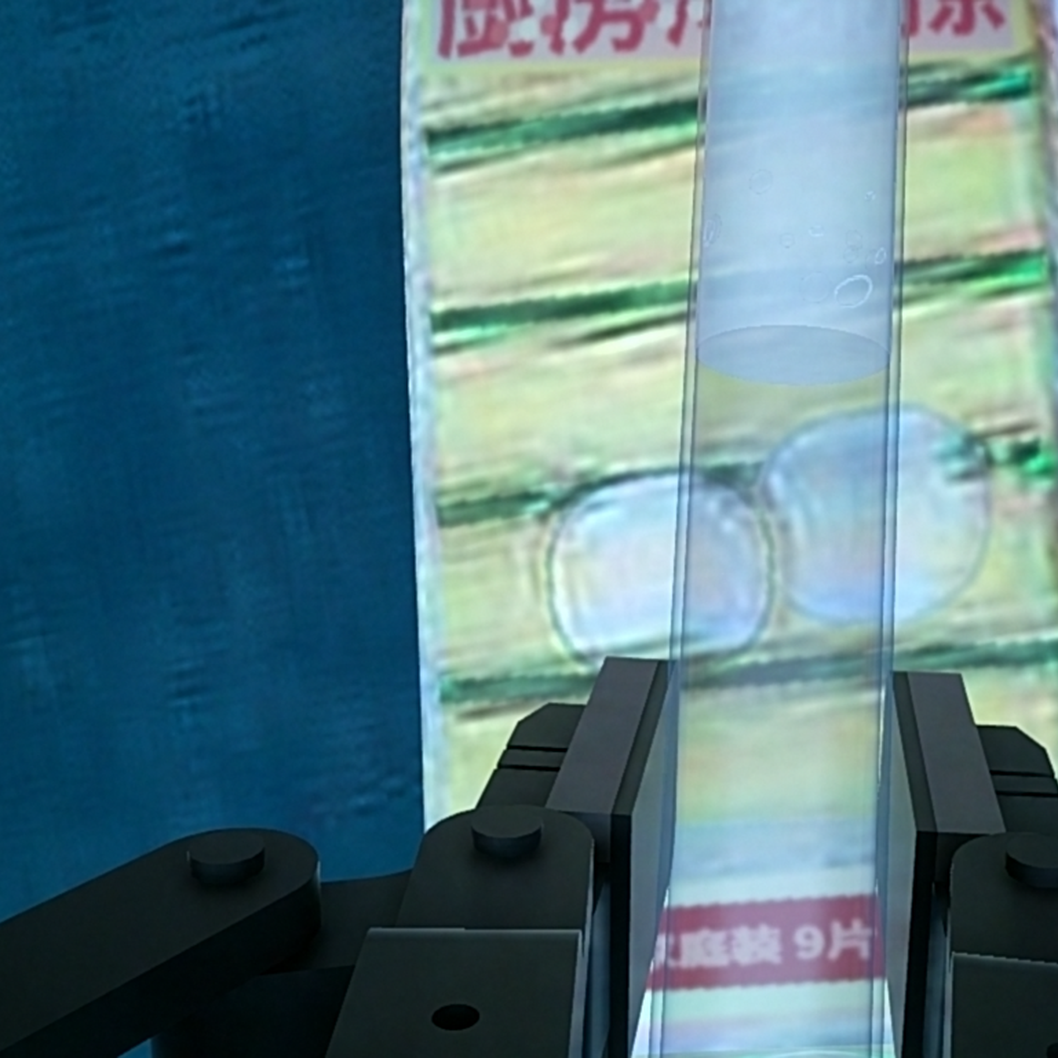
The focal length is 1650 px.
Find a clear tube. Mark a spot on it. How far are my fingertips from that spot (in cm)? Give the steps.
Where the fingertips would meet: pixel (776, 789), depth ~ 15.3 cm
Clear tube: pixel (799, 573), depth ~ 14.1 cm
Forward = object depth - fingertip depth = 14.1 - 15.3 = -1.2 cm
Right of the fingertips ~ 0.1 cm
Down from the fingertips ~ -2.0 cm
Distance = sqrt(forward**2 + right**2 + down**2) = sqrt((-1.2)**2 + 0.1**2 + (-2.0)**2) = 2.3 cm
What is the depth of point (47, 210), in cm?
35.7
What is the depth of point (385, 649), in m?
0.342
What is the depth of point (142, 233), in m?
0.353
